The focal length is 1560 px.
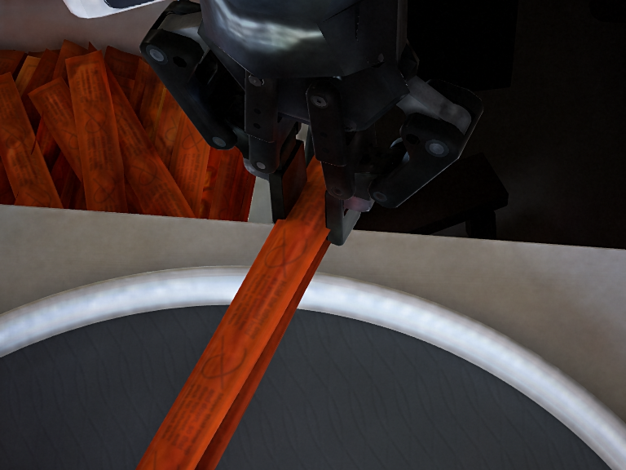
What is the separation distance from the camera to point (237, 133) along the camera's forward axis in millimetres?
626

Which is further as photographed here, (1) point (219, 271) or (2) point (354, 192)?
(1) point (219, 271)

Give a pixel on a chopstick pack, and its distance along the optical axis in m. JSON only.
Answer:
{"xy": [182, 449], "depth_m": 0.594}

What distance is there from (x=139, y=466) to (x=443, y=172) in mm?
1200

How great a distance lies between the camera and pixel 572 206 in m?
1.826

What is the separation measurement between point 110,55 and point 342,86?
1.586ft

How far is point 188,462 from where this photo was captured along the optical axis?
0.591m

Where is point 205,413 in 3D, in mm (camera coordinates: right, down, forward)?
(-41, 69, 603)

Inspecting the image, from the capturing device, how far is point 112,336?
71.5 centimetres

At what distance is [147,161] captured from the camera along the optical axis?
0.952 m

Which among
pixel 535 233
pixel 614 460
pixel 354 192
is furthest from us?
pixel 535 233

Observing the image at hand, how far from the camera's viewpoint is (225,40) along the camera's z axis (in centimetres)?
54.1

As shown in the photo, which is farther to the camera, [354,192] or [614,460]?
[614,460]

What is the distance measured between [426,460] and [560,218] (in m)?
1.176

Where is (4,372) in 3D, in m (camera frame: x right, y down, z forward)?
(-0.140, 0.062, 0.707)

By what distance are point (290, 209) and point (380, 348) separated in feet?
0.290

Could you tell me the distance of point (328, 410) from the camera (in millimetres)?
688

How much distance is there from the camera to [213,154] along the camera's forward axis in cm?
97.3
